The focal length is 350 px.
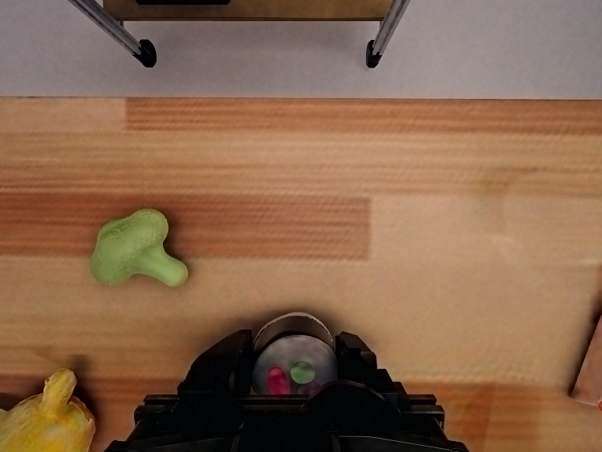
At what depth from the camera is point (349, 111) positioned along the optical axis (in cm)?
16.4

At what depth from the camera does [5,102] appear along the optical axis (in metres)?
0.17

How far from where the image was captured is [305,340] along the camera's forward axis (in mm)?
139

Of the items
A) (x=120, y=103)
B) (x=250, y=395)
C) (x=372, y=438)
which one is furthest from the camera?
(x=120, y=103)

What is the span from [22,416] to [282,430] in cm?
12.7

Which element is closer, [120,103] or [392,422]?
[392,422]

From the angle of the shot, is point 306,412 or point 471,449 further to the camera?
point 471,449

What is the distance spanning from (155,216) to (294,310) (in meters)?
0.08

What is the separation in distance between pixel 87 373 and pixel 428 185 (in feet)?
0.63

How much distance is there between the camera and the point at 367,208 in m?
0.17

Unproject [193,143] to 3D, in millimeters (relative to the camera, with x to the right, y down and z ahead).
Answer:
(-51, -39, 165)

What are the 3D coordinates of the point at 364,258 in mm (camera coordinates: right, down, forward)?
(31, 16, 168)

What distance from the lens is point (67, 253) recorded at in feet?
0.56

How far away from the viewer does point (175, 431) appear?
106 millimetres

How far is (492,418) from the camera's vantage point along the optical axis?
17.3 centimetres

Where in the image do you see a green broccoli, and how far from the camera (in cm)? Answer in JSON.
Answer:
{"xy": [135, 249], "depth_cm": 14.4}

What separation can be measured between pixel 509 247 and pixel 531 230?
13 mm

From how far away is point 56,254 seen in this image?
170 mm
